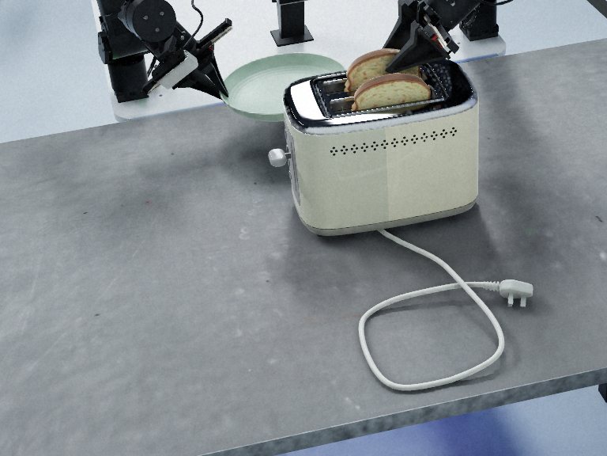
What's the z-distance of the white power cord at pixel (504, 290) from the camera?
Answer:
4.9 ft
What's the z-distance of the bread slice at pixel (367, 94) from the camera?
Answer:
5.1 ft
Which has the larger depth value, the beige toaster at pixel (370, 171) or the spot at pixel (388, 409)?
Answer:
The beige toaster at pixel (370, 171)
Which is more close to camera, the spot at pixel (44, 426) or the spot at pixel (382, 39)?
Answer:
The spot at pixel (44, 426)
How far off is the spot at pixel (515, 376) from whoever took this picture?
Answer:
4.6 ft
Tell me how far into the scene the spot at pixel (530, 283) sits, measured from the camera.
Answer:
5.0 ft
From the camera's point of view, is the spot at pixel (435, 310) more than 6 ft away?
Answer:
No
